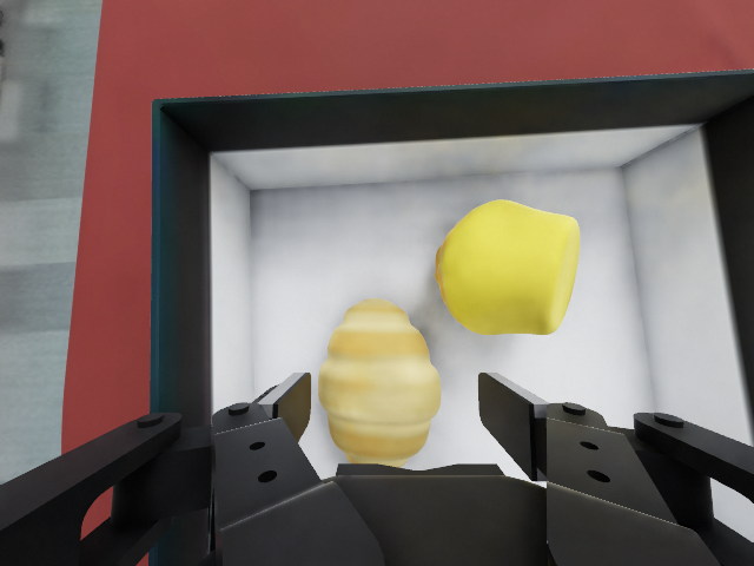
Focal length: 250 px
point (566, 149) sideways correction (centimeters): 9.8 right
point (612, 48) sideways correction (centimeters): 15.8 right
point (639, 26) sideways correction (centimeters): 17.9 right
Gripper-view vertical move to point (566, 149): up
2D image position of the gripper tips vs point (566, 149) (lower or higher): lower
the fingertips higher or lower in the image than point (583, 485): higher
